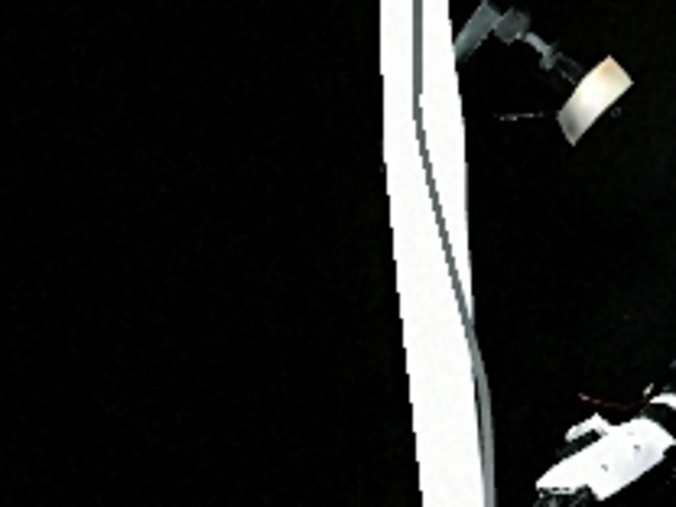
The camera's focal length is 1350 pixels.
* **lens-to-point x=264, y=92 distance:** 99.3 cm
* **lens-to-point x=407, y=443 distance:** 100.4 cm
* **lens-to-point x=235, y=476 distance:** 98.5 cm
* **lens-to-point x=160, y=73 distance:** 97.9 cm
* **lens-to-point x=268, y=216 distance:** 99.9 cm
